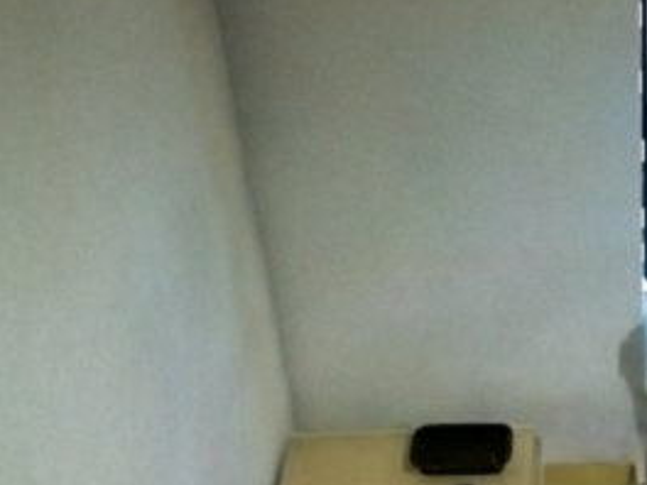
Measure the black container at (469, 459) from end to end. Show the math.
Actual size ≈ 22.7 cm
Edges: (409, 449), (511, 449)
Size in the image = 511 - 409 = 102 px
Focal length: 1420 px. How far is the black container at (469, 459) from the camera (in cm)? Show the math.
Distance = focal length * actual size / size in the image = 1420 * 22.7 / 102 = 316.0 cm
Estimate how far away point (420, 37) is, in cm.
275.4
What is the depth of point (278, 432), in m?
3.191
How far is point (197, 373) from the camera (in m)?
2.619
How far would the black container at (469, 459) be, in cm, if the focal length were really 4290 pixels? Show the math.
Distance = focal length * actual size / size in the image = 4290 * 22.7 / 102 = 954.7 cm
